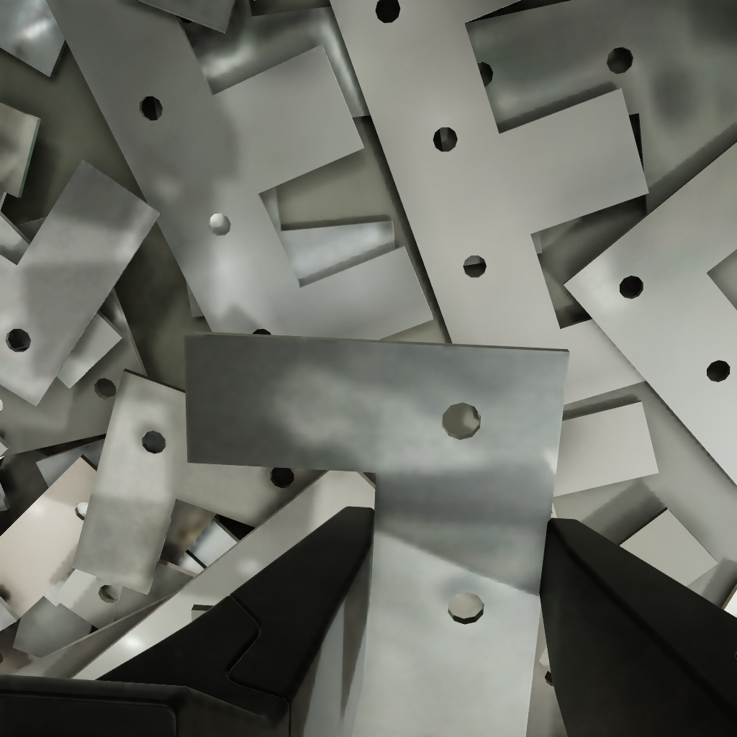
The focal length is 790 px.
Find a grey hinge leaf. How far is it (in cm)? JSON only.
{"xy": [63, 268], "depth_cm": 15.9}
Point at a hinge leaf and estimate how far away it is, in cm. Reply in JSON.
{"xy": [292, 100], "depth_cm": 16.2}
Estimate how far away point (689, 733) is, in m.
0.064
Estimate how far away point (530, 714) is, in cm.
20.1
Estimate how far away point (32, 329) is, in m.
0.161
